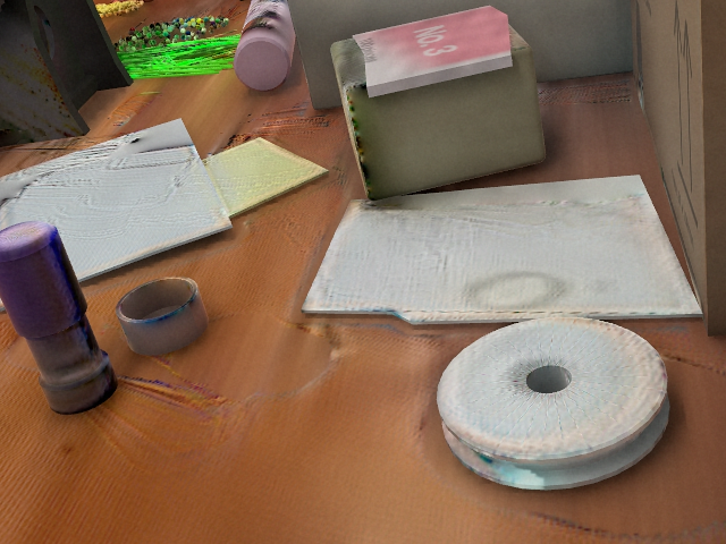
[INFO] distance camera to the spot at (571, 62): 44.4 cm.
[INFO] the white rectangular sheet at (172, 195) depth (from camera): 41.5 cm.
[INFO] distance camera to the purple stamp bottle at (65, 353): 29.5 cm.
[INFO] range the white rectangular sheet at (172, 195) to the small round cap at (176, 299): 8.6 cm.
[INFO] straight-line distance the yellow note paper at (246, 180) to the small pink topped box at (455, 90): 10.3 cm.
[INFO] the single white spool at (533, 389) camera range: 26.0 cm.
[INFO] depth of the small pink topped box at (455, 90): 36.2 cm.
